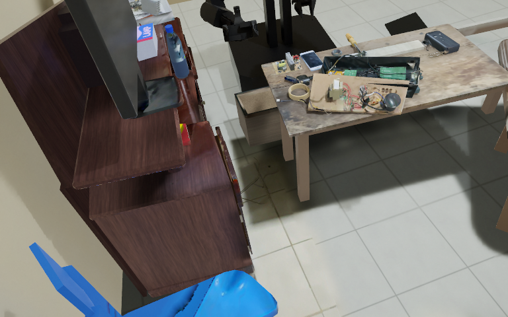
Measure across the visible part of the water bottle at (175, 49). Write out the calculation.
Actual size ≈ 21.2 cm
Edge pixels: (171, 32), (183, 78)
Apparent size = √((183 − 171)² + (78 − 32)²) = 48 px
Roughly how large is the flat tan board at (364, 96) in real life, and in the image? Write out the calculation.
Actual size ≈ 35.2 cm
Edge pixels: (310, 92), (404, 100)
Apparent size = √((404 − 310)² + (100 − 92)²) = 94 px
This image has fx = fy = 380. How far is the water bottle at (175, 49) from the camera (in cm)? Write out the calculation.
Depth = focal length × actual size ÷ apparent size = 380 × 21.2 ÷ 48 = 167.8 cm
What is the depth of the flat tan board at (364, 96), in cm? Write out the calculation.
Depth = focal length × actual size ÷ apparent size = 380 × 35.2 ÷ 94 = 142.3 cm
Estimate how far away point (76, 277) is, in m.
0.90
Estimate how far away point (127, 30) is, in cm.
111.6
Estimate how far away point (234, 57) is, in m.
2.31
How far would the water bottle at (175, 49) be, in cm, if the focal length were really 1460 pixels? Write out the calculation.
Depth = focal length × actual size ÷ apparent size = 1460 × 21.2 ÷ 48 = 644.8 cm
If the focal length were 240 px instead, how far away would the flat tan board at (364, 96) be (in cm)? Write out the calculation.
Depth = focal length × actual size ÷ apparent size = 240 × 35.2 ÷ 94 = 89.9 cm
